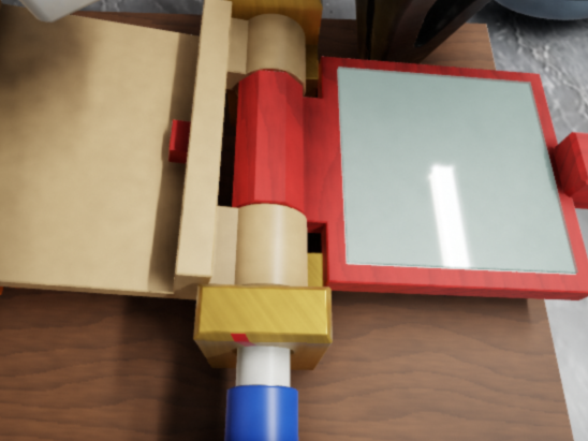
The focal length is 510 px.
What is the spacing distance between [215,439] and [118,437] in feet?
0.069

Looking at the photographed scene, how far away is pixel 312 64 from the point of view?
0.422 ft

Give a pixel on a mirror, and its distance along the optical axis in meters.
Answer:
[466,222], 0.114 meters

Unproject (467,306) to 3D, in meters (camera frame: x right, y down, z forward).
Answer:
(0.043, 0.021, 0.128)

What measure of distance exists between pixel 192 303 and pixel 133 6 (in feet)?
0.393

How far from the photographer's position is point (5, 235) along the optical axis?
3.83 inches

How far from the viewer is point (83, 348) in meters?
0.119

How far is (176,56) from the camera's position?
12.3 centimetres

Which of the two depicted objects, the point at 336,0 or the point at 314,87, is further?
the point at 336,0

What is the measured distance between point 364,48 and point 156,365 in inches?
4.07

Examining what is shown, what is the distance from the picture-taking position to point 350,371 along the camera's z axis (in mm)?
120

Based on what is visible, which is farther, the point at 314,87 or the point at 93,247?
the point at 314,87

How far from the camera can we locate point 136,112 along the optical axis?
11.5 centimetres

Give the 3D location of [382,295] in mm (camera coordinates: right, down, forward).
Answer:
(22, 19, 128)

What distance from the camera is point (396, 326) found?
12.5 cm

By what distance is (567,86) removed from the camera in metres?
0.179

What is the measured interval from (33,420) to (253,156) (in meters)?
0.076
